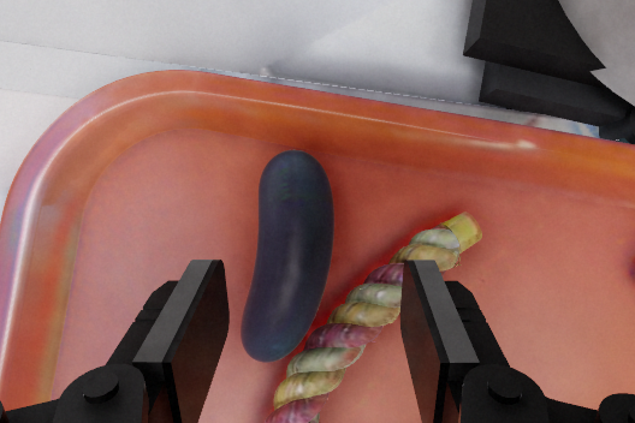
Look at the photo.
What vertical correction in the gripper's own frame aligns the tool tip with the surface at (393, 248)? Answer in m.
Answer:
Down by 0.019 meters
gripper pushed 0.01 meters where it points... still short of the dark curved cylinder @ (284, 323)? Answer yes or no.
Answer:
Yes
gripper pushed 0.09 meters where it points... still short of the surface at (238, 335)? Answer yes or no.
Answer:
No
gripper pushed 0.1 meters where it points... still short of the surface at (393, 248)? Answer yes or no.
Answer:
No
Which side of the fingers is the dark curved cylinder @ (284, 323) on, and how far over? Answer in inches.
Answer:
Left by 0.4 inches
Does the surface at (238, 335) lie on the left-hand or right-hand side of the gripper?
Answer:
Left
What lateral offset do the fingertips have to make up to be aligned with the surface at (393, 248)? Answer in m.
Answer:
Right by 0.028 meters
